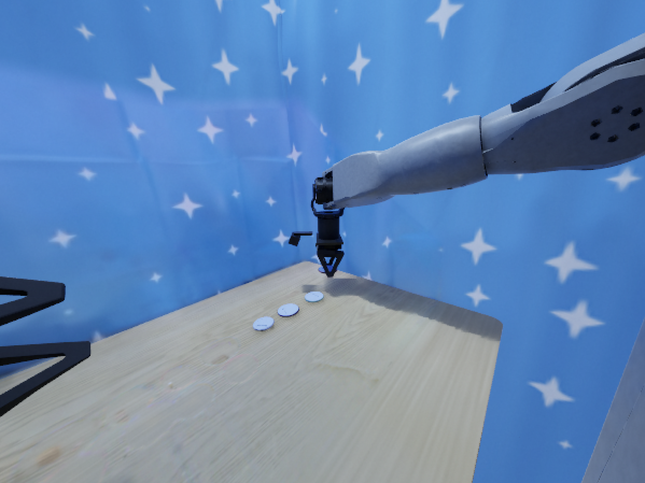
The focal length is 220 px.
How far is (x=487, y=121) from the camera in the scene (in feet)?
0.96

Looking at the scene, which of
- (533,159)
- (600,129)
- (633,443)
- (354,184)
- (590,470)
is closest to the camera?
(633,443)

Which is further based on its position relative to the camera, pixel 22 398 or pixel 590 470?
pixel 22 398

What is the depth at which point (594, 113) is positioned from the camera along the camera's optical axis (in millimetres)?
222

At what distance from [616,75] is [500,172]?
126 millimetres

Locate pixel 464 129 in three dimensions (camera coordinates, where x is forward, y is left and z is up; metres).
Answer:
(0.302, -0.206, 0.159)

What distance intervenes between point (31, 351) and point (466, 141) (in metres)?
0.52

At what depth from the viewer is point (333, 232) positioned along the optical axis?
543 mm

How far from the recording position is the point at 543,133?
0.25 m

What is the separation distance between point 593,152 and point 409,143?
8.40 inches

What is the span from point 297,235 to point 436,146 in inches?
13.99

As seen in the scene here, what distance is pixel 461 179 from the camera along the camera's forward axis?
1.067 feet

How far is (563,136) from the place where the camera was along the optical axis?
24.4 centimetres

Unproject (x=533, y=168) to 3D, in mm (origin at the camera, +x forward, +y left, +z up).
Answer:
(276, -282, 96)

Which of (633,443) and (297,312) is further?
(297,312)

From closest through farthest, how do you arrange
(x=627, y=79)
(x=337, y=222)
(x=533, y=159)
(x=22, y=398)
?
(x=22, y=398) < (x=627, y=79) < (x=533, y=159) < (x=337, y=222)

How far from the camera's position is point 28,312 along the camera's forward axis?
0.471 ft

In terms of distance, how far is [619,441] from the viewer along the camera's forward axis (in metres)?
0.08

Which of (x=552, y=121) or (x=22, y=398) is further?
(x=552, y=121)

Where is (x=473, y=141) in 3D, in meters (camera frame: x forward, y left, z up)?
(0.294, -0.213, 0.138)

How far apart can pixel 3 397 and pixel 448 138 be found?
51.9 centimetres

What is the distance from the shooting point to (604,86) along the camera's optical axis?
8.20 inches

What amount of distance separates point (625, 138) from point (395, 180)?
0.25 m
